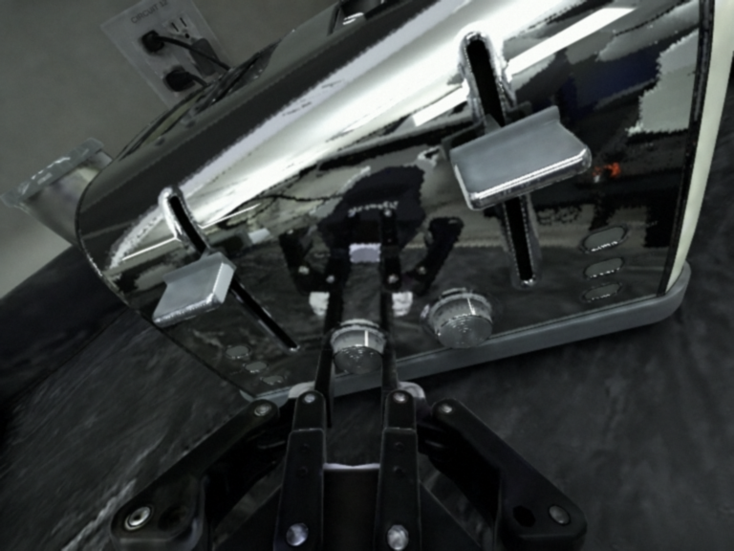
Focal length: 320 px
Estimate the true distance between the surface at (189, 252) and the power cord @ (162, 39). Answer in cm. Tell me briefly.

The 3D distance between the surface at (189, 252) and the power cord @ (162, 39) comes to 38.6 centimeters.

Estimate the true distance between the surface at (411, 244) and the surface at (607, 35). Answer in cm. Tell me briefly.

The 3D distance between the surface at (411, 244) and the surface at (607, 35) comes to 8.5 centimeters.

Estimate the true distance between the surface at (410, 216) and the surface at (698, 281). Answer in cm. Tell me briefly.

The 3D distance between the surface at (410, 216) and the surface at (698, 281) comes to 17.5 centimeters.

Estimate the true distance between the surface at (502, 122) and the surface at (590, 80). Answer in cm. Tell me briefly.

The 3D distance between the surface at (502, 122) and the surface at (590, 80) comes to 2.7 centimeters.

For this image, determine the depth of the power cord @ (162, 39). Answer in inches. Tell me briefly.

The camera sees the power cord @ (162, 39) at a depth of 14.7 inches.

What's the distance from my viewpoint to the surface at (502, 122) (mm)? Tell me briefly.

The z-distance from the camera to the surface at (502, 122) is 116 millimeters.

